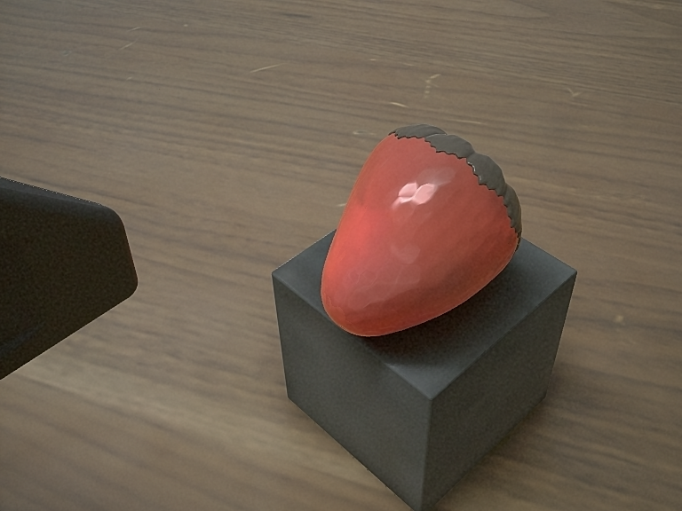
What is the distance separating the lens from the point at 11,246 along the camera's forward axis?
0.079 m

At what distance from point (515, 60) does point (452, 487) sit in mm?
211

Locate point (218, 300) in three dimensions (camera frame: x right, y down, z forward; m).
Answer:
(-0.040, 0.014, 0.262)

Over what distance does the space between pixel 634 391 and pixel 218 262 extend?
0.137 meters

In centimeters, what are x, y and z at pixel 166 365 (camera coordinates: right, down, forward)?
(-5.2, 3.3, 24.4)

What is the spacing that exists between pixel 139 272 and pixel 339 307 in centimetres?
12.4

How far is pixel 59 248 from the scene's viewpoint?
0.272ft

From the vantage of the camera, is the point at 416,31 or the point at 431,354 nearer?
the point at 431,354

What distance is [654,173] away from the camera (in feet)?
0.982

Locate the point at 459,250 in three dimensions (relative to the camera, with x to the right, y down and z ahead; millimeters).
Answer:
(23, -1, 159)

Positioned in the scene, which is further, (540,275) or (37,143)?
(37,143)

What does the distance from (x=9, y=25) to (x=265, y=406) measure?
0.261 metres

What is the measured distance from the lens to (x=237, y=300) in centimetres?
26.1

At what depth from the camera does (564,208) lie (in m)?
0.288

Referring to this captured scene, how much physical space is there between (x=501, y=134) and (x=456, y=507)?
0.161 meters

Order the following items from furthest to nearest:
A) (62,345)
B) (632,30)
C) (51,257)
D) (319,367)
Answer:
(632,30) > (62,345) > (319,367) > (51,257)

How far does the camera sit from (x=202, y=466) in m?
0.219

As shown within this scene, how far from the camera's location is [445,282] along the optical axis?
0.159 metres

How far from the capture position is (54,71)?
1.184 feet

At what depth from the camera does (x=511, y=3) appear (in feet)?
1.286

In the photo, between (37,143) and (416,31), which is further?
(416,31)

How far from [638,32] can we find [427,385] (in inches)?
10.37

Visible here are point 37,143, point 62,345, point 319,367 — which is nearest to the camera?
point 319,367
